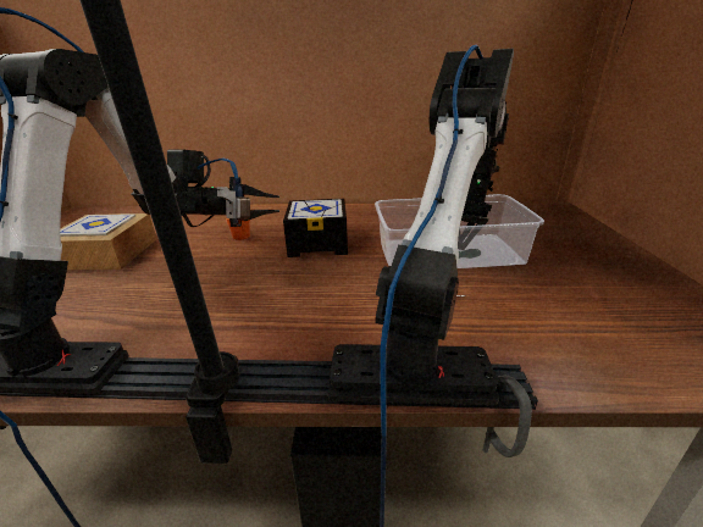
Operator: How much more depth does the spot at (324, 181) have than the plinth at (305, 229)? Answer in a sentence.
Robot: Relative to the plinth at (305, 229), the spot at (324, 181) is further back by 33.3 cm.
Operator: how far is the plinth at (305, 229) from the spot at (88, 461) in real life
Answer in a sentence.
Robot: The estimated distance from the plinth at (305, 229) to the spot at (88, 461) is 112.7 cm.
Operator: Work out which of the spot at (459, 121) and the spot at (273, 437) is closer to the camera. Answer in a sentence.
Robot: Of the spot at (459, 121) and the spot at (273, 437), the lower depth value goes to the spot at (459, 121).
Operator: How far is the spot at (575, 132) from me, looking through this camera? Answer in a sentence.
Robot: The z-distance from the camera to the spot at (575, 132) is 103.5 cm.
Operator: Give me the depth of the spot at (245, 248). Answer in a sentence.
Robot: As far as I can tell, the spot at (245, 248) is 88.6 cm from the camera.
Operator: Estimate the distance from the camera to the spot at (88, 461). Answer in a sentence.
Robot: The spot at (88, 461) has a depth from the camera of 119.8 cm.
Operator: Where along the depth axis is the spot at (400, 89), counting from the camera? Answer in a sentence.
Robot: The distance between the camera and the spot at (400, 89) comes out to 100.6 cm.
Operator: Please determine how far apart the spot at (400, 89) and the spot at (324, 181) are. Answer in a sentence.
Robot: The direct distance between the spot at (400, 89) and the spot at (324, 181) works out to 33.8 cm.
